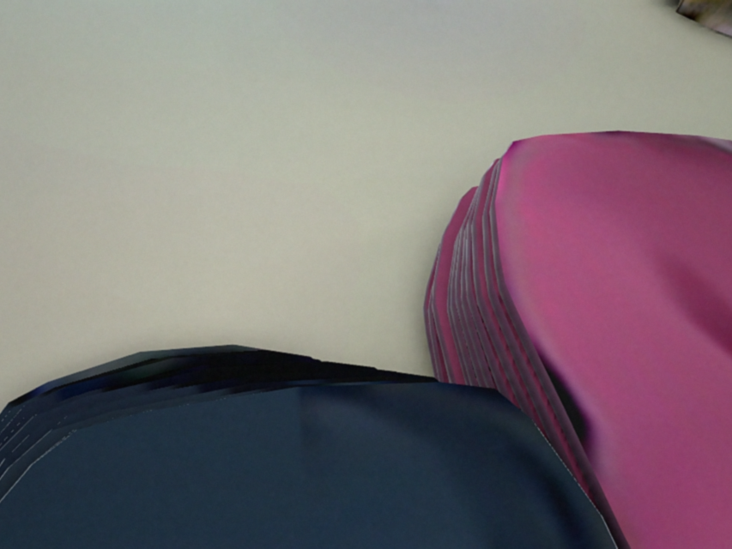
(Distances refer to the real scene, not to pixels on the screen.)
What is the distance between the point at 324,468 and the point at 569,449, measured point to point?
Answer: roughly 3.9 cm
Which object lies further away from the lens, the point at 695,250 or the point at 410,343?
Answer: the point at 410,343
Which is the far one, the point at 569,449 or the point at 60,208?
Answer: the point at 60,208
Where along the depth axis is the point at 324,468, counting from the camera?
Answer: roughly 10.4 cm
Give me the depth of the point at 558,497.
Answer: roughly 10.4 cm
What distance separates the point at 241,529 from the camera?
Answer: roughly 9.7 cm
